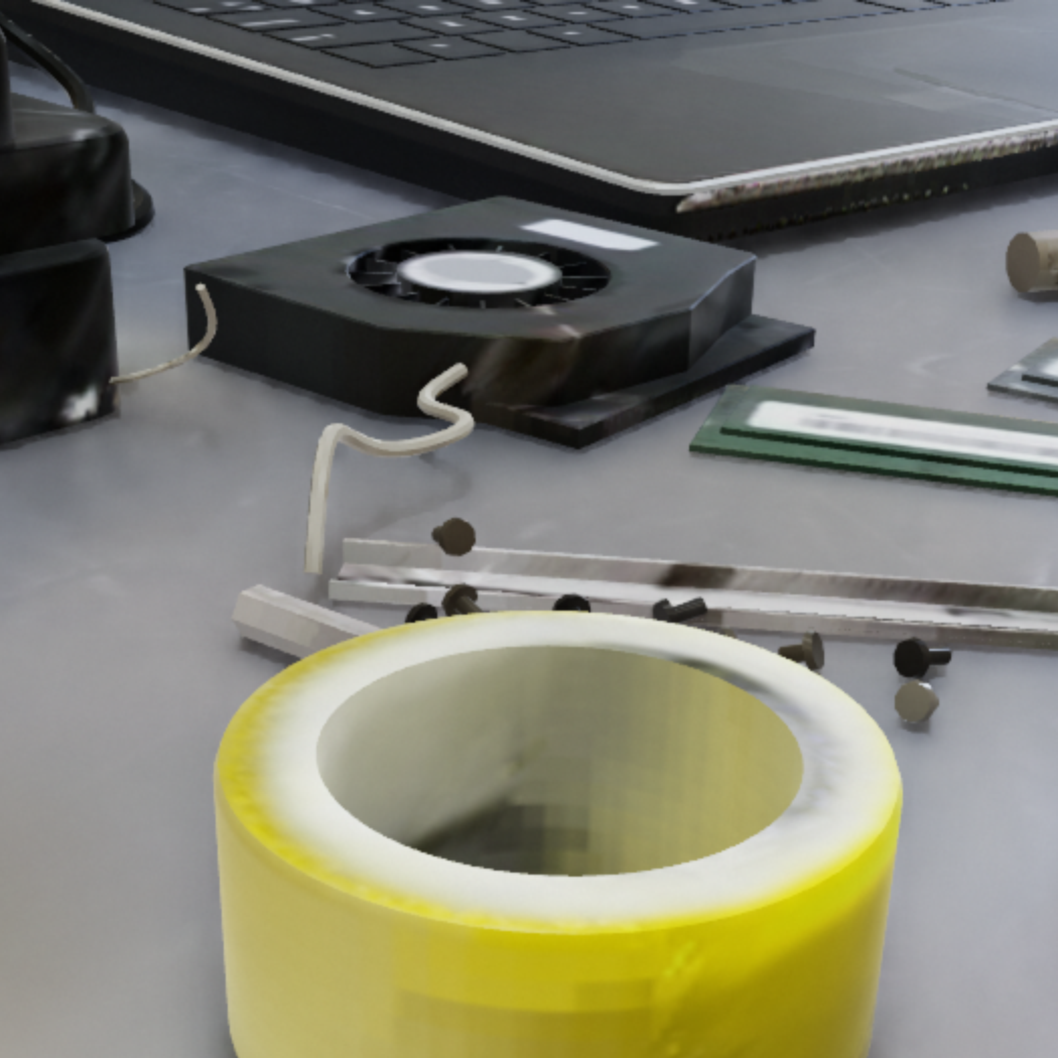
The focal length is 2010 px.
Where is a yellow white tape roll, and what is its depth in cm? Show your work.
Pixel: (567, 1030)
Edge pixels: (221, 910), (888, 910)
Apparent span = 888 - 221 = 667 px
Physical span ~ 4.5 cm
Depth = focal length * physical span / apparent span = 2010 * 4.5 / 667 = 13.6 cm
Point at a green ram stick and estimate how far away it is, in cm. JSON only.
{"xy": [970, 452], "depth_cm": 26.2}
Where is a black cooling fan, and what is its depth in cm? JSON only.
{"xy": [601, 341], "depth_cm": 26.9}
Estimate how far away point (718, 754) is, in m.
0.157
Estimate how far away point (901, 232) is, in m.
0.376
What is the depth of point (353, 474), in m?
0.253
